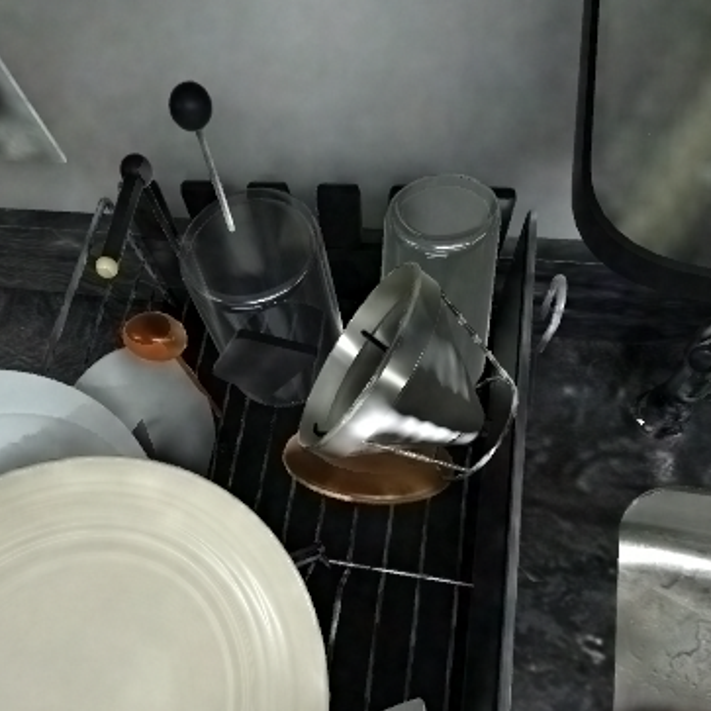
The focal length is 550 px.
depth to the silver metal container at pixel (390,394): 0.233 meters.
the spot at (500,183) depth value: 0.388 meters.
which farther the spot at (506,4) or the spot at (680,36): The spot at (506,4).
